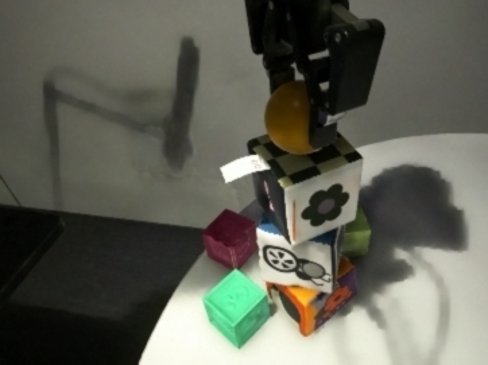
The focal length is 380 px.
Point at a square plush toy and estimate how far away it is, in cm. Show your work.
Location: (298, 263)
Edge pixels: (257, 246), (339, 259)
Apparent size = sqrt((339 - 257)^2 + (259 - 246)^2) = 83 px
Physical size ≈ 8.6 cm
Distance = focal length * physical size / apparent size = 380 * 8.6 / 83 = 39.4 cm
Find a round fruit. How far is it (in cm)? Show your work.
Location: (283, 132)
Edge pixels: (281, 85), (294, 153)
Apparent size = sqrt((294 - 281)^2 + (153 - 85)^2) = 69 px
Physical size ≈ 5.5 cm
Distance = focal length * physical size / apparent size = 380 * 5.5 / 69 = 30.3 cm
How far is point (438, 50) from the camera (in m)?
0.929
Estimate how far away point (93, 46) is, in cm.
111.9
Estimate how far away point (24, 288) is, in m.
1.410
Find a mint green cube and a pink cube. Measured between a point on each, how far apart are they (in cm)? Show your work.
Mint green cube: at (244, 317), depth ≈ 42.9 cm
Pink cube: at (236, 243), depth ≈ 50.0 cm
Difference across the image ≈ 7.2 cm
Depth difference = 50.0 - 42.9 = 7.1 cm
Distance = sqrt(difference across the image^2 + depth difference^2) = sqrt(7.2^2 + 7.1^2) = 10.1 cm
